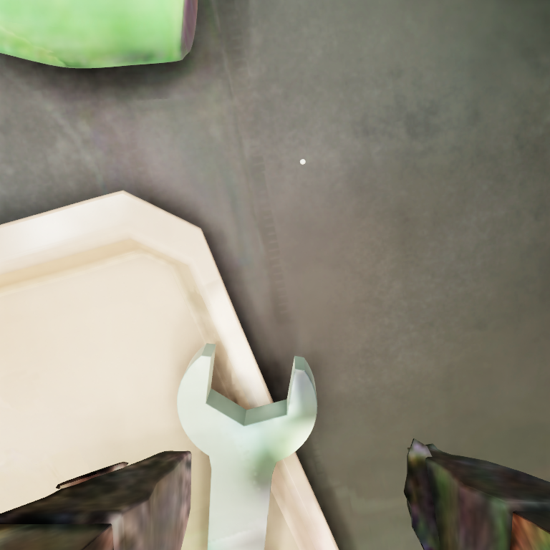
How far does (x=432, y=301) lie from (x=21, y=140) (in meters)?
0.145

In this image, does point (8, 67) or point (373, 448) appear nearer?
point (8, 67)

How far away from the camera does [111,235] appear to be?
4.93 inches

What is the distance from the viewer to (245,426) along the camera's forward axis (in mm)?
132

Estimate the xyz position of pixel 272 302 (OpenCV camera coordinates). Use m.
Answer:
(-0.001, 0.010, 0.149)

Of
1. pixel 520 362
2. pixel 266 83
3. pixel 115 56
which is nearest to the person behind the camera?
pixel 115 56

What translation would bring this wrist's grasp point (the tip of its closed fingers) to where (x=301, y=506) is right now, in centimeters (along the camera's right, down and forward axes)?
(0.7, 5.0, 7.8)

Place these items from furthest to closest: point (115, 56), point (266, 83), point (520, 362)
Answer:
1. point (520, 362)
2. point (266, 83)
3. point (115, 56)

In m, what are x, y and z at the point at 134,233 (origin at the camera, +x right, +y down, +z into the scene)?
(-0.041, -0.012, 0.126)

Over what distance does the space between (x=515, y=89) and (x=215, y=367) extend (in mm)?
137

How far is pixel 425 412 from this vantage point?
0.165m

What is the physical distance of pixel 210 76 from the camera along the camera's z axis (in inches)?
5.19

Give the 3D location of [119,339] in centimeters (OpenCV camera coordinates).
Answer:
(-5.1, 2.1, 14.2)

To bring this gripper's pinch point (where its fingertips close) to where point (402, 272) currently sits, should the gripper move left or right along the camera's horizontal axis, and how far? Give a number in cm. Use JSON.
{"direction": "right", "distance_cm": 4.3}

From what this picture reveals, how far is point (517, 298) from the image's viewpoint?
15.9 cm

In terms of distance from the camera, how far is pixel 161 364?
0.476ft

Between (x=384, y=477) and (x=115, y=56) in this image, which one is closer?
(x=115, y=56)

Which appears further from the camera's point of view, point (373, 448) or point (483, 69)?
point (373, 448)

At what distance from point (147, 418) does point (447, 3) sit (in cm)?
16.7

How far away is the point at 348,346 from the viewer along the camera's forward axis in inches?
6.14

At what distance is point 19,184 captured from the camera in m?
0.132

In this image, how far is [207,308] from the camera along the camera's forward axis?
13.4 centimetres

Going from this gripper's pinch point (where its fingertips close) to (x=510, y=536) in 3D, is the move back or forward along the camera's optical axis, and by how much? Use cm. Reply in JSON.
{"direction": "back", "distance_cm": 2.8}

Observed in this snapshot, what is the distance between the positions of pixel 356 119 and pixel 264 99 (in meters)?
0.030

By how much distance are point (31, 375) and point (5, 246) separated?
4.5 centimetres

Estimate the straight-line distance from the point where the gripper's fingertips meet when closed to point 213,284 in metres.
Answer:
0.068
